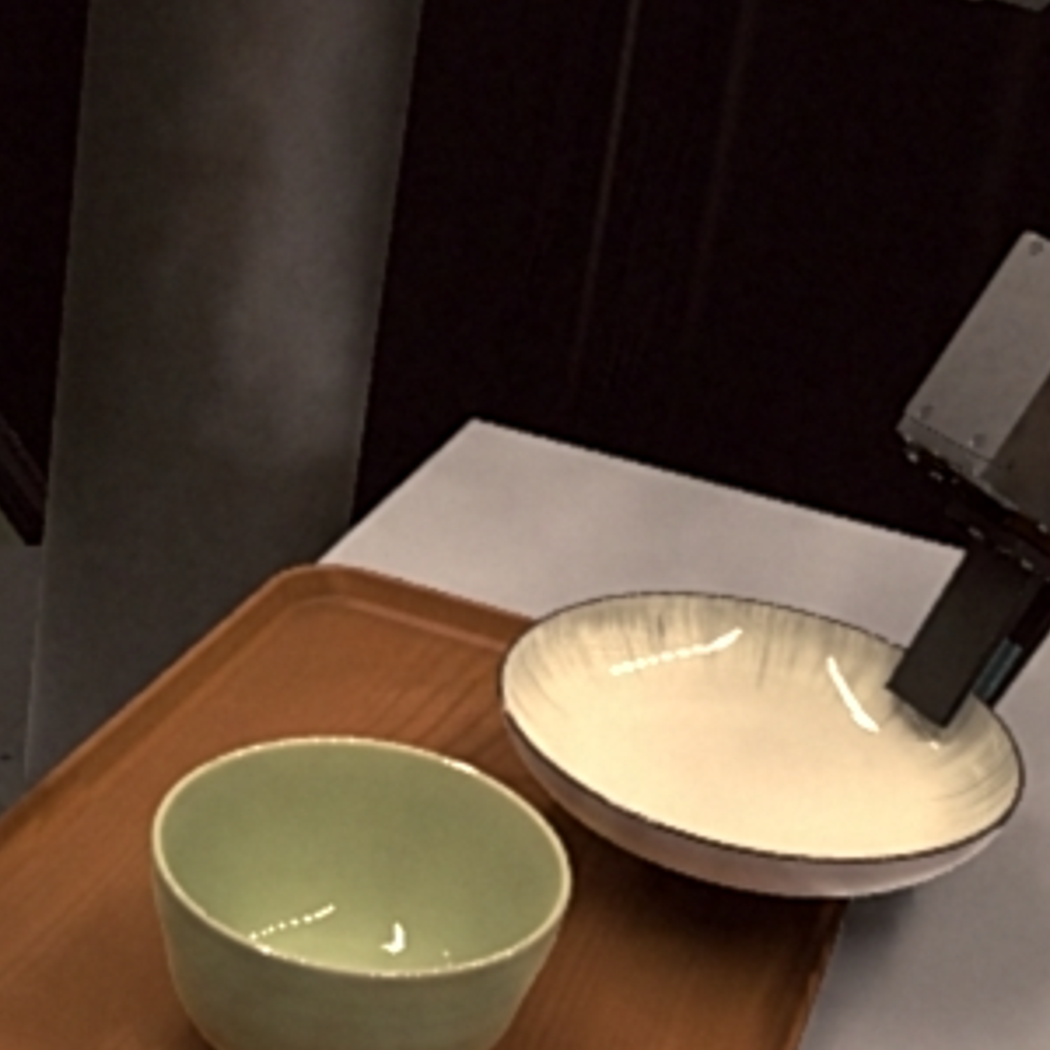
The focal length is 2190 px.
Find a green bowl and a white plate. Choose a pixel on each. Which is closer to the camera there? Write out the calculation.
Green bowl: at (302, 908), depth ~ 68.6 cm
White plate: at (663, 757), depth ~ 76.5 cm
Comparison: 68.6 < 76.5
Closer: green bowl
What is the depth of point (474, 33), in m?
2.178
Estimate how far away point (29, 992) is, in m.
0.654
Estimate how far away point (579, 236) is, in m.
2.198
